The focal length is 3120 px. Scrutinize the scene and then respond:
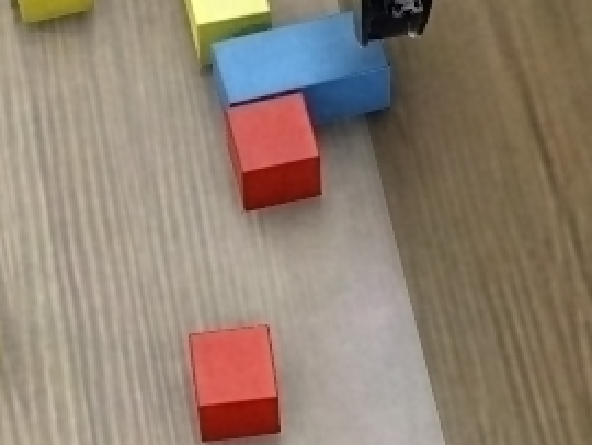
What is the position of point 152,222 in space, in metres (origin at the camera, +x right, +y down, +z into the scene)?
(-0.053, 0.000, 1.147)

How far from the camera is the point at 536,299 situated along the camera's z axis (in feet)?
3.696

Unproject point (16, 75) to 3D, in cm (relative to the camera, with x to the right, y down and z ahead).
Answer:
(-10.6, -5.6, 118.2)

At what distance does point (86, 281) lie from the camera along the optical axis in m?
1.135

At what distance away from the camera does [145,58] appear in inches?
46.63

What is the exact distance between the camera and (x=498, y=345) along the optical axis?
3.665 feet

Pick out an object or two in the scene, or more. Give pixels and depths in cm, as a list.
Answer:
- red cube (279, 123): 113.4 cm
- blue rectangular block (345, 86): 114.9 cm

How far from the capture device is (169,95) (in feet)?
3.856

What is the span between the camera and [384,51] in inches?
45.26

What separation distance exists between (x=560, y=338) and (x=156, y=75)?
0.614ft

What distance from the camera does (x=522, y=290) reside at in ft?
3.702

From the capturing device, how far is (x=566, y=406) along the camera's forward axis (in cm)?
110.4

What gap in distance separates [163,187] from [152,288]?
0.141 feet

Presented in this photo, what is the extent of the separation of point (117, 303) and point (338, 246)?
0.274ft
